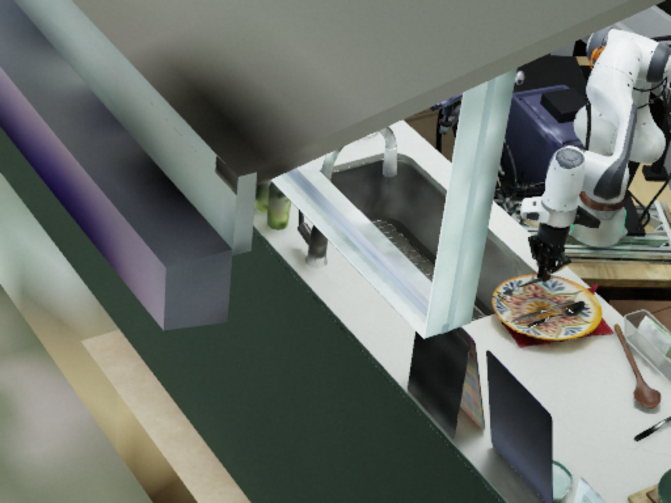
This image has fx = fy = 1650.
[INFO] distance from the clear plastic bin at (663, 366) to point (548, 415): 0.68m
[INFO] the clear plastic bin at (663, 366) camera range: 3.90m
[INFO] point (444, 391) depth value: 3.65m
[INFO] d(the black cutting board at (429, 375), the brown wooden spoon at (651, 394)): 0.56m
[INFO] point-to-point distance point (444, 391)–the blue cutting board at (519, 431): 0.23m
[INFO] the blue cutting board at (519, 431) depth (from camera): 3.50m
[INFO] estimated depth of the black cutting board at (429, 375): 3.70m
